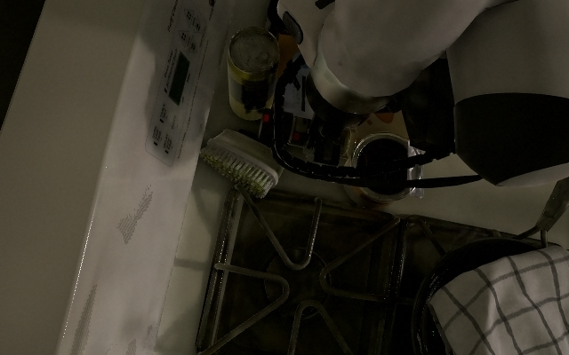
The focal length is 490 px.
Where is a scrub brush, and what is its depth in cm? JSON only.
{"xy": [231, 145], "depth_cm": 61.1}
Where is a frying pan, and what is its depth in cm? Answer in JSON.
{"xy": [561, 192], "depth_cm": 54.4}
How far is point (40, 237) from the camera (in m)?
0.328
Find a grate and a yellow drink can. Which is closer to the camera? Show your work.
Grate: at (421, 224), depth ≈ 59.5 cm
Yellow drink can: at (252, 62), depth ≈ 51.0 cm
Depths: 51.0 < 59.5
Answer: yellow drink can
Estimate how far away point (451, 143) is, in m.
0.443
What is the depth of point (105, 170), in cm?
34.3
